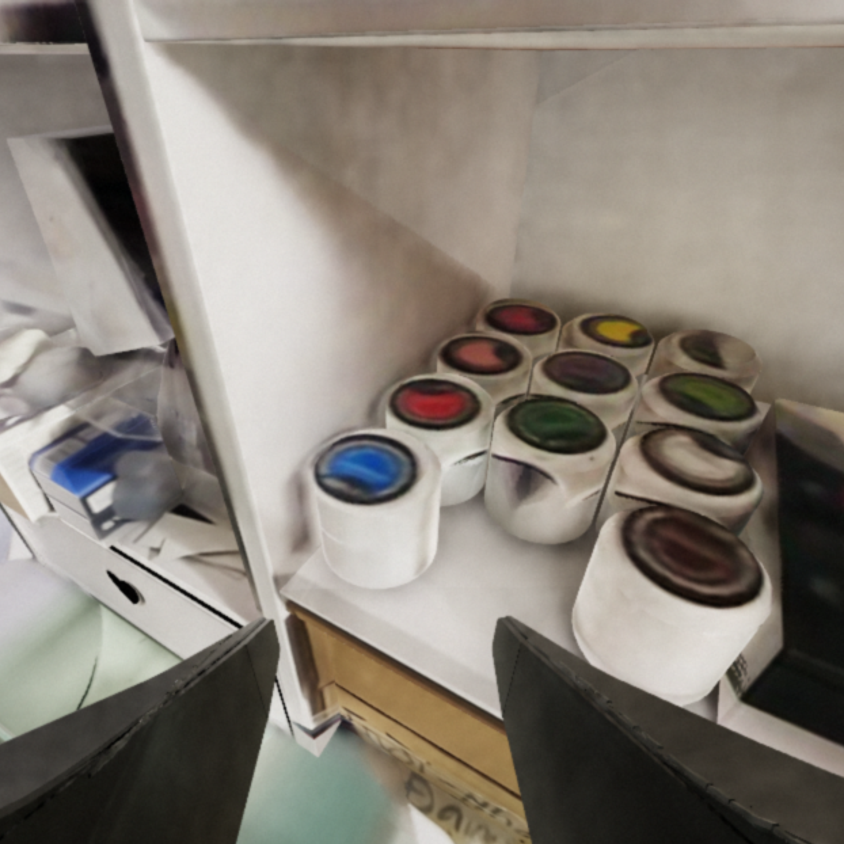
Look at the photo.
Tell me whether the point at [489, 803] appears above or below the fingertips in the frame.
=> below
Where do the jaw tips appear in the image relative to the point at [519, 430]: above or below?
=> below
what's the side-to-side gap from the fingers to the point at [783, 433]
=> right: 120 millimetres
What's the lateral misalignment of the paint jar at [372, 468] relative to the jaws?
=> left: 4 millimetres
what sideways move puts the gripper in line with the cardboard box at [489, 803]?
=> right: 39 millimetres
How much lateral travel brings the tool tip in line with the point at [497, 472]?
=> right: 34 millimetres
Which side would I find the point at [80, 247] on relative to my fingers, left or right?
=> left
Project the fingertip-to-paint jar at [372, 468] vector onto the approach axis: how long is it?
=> approximately 43 millimetres
